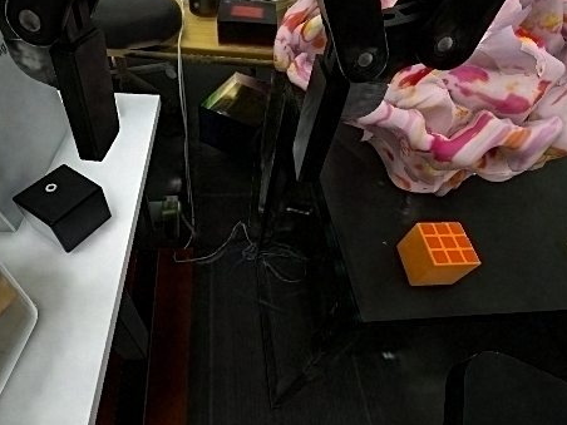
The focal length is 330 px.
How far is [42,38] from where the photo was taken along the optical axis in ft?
0.236

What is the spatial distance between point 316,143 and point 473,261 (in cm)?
34.0

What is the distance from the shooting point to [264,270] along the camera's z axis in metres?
1.179

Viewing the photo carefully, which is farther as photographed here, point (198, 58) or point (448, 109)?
point (198, 58)

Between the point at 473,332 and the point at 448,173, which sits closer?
the point at 448,173

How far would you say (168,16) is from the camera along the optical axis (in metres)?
0.565

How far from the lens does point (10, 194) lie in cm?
40.1

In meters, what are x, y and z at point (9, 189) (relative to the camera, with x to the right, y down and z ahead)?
(-0.363, -0.030, 0.397)

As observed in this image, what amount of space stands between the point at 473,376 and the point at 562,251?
42.3cm

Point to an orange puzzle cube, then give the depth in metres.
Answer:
(440,245), 0.381 metres

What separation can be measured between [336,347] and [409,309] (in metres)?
0.166

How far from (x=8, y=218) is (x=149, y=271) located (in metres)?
0.713

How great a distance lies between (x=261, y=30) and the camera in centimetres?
61.8

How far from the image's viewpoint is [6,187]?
15.44 inches

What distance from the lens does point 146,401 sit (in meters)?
0.901

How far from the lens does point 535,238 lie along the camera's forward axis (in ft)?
1.614

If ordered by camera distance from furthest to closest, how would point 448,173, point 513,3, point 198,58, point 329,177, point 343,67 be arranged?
point 198,58 → point 329,177 → point 448,173 → point 513,3 → point 343,67

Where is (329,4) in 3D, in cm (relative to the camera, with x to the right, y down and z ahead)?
(1.0, -4.8, 7.2)
